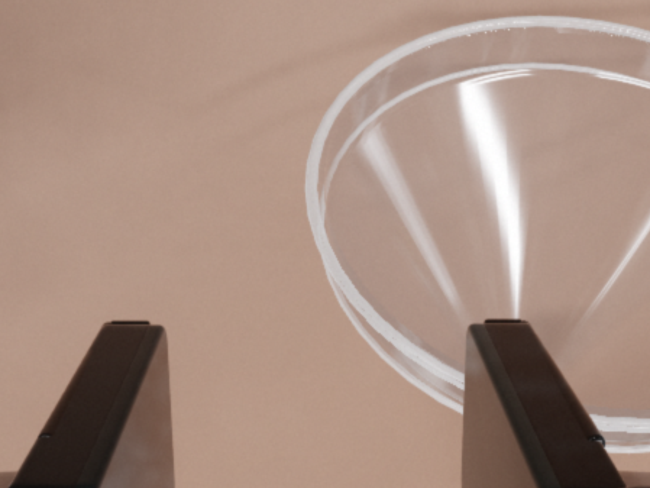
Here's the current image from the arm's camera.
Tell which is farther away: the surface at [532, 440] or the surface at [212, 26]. The surface at [212, 26]
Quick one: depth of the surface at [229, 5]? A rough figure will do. Roughly 21 cm
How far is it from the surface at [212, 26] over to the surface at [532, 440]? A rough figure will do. Roughly 14 cm
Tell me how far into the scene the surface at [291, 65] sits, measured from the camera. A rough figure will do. Roughly 21 cm
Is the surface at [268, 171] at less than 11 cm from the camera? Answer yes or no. No
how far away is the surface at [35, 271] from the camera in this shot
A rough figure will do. Roughly 23 cm
